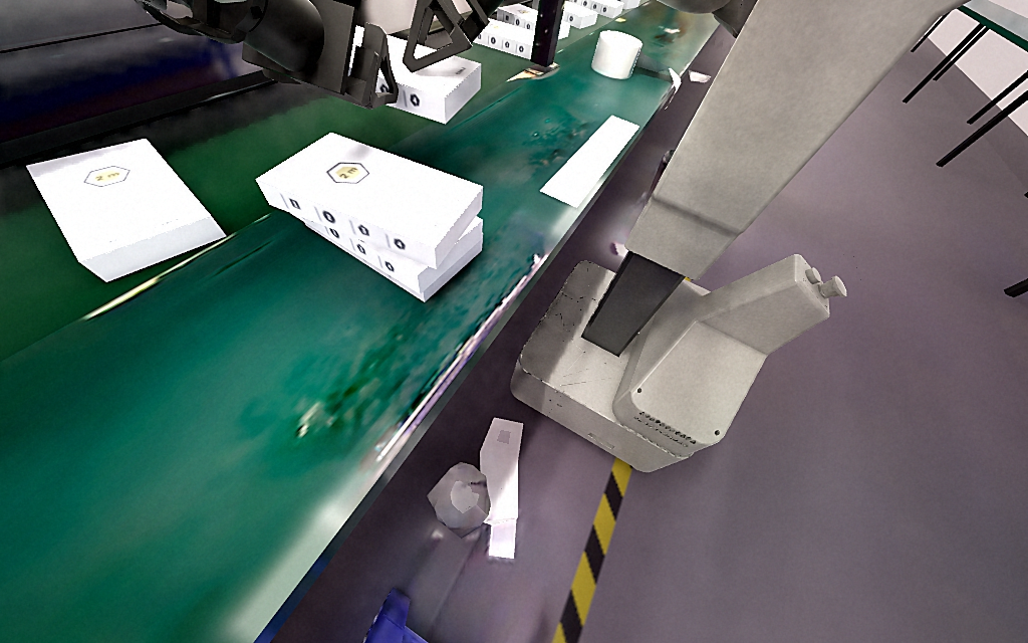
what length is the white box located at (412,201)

Approximately 19.6 cm.

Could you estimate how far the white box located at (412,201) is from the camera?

Roughly 32.7 cm.

